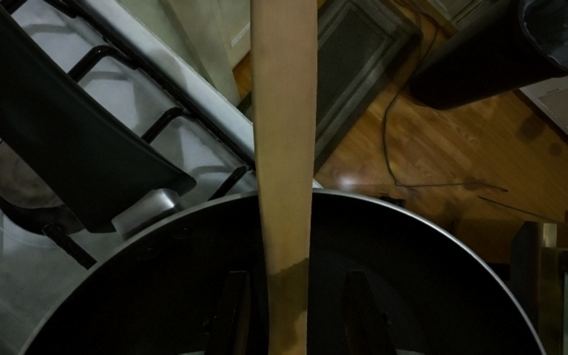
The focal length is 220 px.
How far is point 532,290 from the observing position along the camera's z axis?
45.2 cm

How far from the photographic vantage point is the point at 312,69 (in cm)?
8.2

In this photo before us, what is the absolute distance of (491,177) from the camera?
46.85 inches

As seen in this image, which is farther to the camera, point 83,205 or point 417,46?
point 417,46

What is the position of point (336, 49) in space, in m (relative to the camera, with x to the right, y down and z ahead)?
(0.262, -0.642, 1.119)

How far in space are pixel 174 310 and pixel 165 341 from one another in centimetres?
1.9

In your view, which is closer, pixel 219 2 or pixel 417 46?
pixel 219 2

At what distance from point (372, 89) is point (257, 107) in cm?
122.0

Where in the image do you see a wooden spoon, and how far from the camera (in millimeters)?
(283, 22), 79 millimeters

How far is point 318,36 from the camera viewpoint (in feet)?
3.647

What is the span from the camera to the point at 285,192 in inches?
3.52

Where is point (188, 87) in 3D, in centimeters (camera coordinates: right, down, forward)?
(-7.3, -6.8, 16.9)

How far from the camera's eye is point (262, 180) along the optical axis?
0.290 ft

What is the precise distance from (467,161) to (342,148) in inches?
26.77

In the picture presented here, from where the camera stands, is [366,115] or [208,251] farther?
[366,115]

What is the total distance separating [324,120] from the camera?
43.62 inches

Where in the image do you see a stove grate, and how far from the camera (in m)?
[60,5], 0.154 m

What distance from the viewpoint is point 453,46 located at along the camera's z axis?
0.921 meters

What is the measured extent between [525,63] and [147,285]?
3.670 feet
